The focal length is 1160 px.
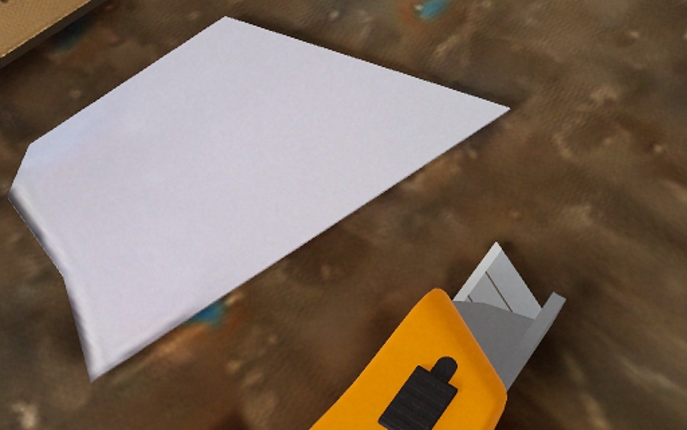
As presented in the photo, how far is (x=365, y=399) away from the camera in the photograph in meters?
0.212

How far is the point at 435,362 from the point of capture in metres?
0.217

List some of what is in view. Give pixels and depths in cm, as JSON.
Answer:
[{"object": "yellow utility knife", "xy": [430, 368], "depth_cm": 21.6}, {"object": "white paper", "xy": [314, 140], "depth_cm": 25.9}]

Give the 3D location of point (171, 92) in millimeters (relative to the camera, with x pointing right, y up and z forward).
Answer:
(-40, 28, 267)

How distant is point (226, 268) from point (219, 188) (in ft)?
0.067

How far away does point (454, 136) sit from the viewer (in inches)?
10.25

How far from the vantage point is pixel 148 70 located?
0.887ft

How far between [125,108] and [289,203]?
0.046 metres

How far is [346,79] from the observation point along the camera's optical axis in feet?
0.884

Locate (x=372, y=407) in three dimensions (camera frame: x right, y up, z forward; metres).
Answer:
(0.005, -0.035, 0.212)

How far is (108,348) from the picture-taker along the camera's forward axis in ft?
0.750

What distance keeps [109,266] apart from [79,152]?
3.1cm

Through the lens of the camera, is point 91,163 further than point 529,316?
Yes

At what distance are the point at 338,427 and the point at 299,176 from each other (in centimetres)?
6.5

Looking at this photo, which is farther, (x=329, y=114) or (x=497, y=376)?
(x=329, y=114)

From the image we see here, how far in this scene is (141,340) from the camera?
23.0cm

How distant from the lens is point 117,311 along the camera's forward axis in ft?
0.766

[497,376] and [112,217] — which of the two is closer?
[497,376]
